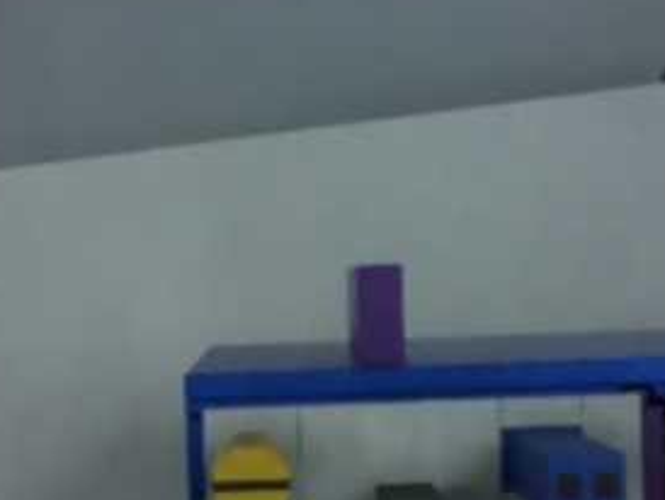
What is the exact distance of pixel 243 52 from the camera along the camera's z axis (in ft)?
1.47

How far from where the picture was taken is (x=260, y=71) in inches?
18.09

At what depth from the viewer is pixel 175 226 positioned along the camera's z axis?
16.64 inches

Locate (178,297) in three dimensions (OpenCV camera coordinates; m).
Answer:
(-0.068, 0.021, 0.394)

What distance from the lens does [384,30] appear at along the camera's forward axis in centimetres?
45.9

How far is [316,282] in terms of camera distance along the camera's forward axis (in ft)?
1.32

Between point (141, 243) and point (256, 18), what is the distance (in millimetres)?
120

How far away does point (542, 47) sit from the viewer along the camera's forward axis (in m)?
0.49

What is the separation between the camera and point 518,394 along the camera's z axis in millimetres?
197

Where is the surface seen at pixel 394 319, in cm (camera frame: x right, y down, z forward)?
(1.3, 1.5, 19.9)

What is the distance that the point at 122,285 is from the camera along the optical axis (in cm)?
39.7

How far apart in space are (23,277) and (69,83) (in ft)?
0.34

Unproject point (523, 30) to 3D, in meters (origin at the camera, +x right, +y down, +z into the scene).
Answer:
(0.094, -0.109, 0.479)

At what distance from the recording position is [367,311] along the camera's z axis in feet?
0.65
